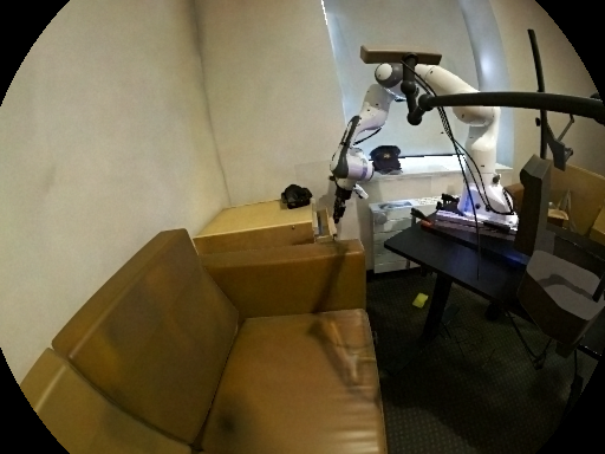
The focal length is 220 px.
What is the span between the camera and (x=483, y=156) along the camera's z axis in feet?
1.58

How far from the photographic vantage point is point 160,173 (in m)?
0.75

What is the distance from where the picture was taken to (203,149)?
1103mm

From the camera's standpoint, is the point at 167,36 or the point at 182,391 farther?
the point at 167,36

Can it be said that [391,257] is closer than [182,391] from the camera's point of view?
No

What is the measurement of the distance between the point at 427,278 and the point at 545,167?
1356 millimetres

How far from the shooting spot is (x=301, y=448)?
1.172ft

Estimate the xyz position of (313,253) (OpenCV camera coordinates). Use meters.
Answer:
(0.038, 0.089, 0.748)

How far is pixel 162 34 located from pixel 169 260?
1.05 meters

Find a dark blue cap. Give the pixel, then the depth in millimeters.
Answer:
(381, 155), 1274 millimeters

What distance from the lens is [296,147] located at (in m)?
1.23

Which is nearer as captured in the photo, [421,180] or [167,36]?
[167,36]

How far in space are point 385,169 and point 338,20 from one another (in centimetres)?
119.2

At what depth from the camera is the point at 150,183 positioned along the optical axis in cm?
69.3

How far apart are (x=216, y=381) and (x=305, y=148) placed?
119.3 cm

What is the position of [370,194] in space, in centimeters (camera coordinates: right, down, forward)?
(41.5, -19.9, 131.7)

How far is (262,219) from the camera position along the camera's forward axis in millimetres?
1024

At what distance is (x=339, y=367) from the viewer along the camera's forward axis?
0.57m
